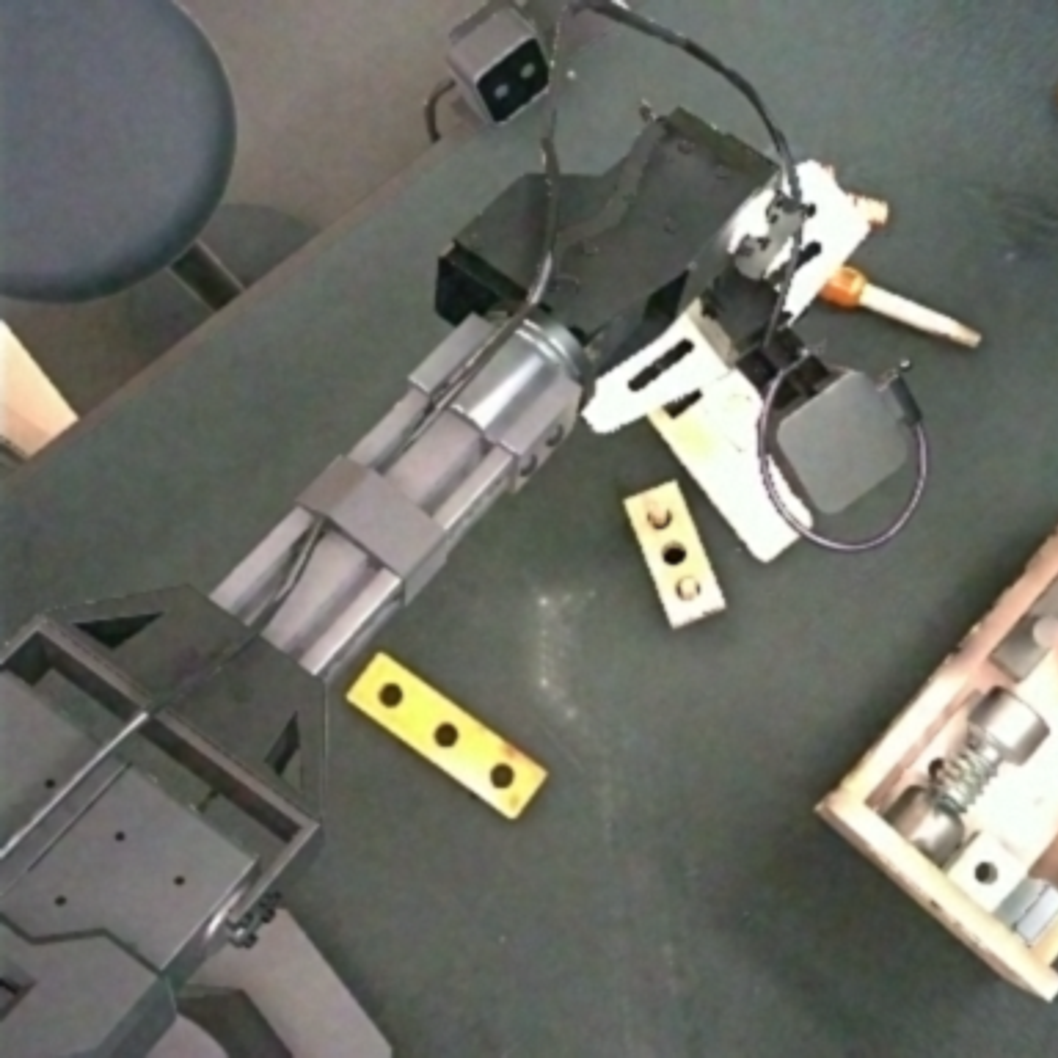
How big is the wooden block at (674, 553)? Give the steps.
Physical size ~ 6.9 cm
Endpoints: (649, 490), (698, 613)
Size in pixels = sqrt((698 - 649)**2 + (613 - 490)**2) = 132 px
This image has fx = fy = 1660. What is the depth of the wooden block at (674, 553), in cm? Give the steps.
Distance = focal length * physical size / size in pixels = 1660 * 6.9 / 132 = 86.8 cm
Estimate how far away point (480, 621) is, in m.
0.87
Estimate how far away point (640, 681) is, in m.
0.86
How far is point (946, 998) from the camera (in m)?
0.83
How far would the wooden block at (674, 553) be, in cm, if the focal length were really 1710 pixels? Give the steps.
Distance = focal length * physical size / size in pixels = 1710 * 6.9 / 132 = 89.4 cm
